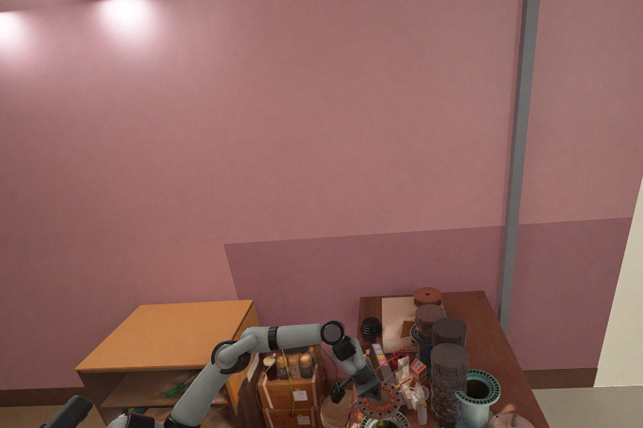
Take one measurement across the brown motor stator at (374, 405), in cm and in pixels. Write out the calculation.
Actual size ≈ 13.0 cm
Endpoints: (364, 415), (395, 387)
Apparent size = sqrt((395 - 364)^2 + (415 - 387)^2) = 42 px
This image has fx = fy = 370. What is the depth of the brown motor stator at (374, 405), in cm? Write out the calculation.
Depth = focal length * actual size / apparent size = 370 * 13.0 / 42 = 114.5 cm
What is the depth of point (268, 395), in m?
2.19
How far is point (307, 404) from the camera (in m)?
2.22
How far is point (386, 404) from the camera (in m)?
1.08
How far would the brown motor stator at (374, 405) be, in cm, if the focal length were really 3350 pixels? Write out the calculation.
Depth = focal length * actual size / apparent size = 3350 * 13.0 / 42 = 1036.9 cm
